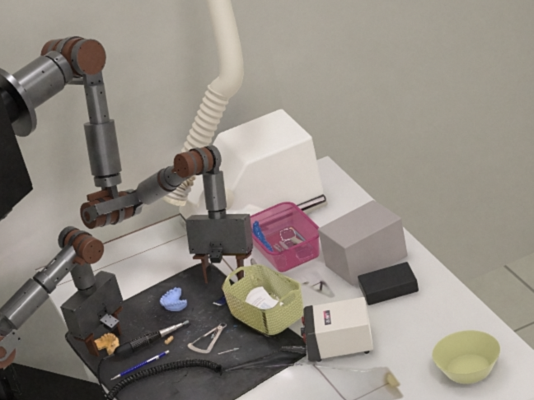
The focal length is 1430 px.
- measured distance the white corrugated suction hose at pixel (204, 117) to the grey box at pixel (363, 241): 49 centimetres.
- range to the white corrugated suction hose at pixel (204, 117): 337 centimetres.
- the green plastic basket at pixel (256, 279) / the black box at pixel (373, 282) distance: 27 centimetres.
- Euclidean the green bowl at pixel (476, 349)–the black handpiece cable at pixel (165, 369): 69 centimetres.
